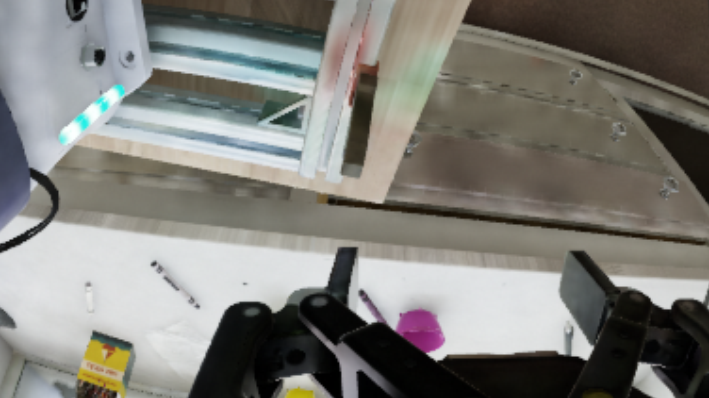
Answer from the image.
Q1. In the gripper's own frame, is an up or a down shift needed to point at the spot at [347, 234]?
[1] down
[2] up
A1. 1

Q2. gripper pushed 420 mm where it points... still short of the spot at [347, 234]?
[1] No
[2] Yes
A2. 1

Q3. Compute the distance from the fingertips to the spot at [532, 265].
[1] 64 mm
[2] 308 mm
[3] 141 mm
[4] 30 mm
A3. 2

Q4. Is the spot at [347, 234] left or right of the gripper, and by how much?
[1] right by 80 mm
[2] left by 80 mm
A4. 2

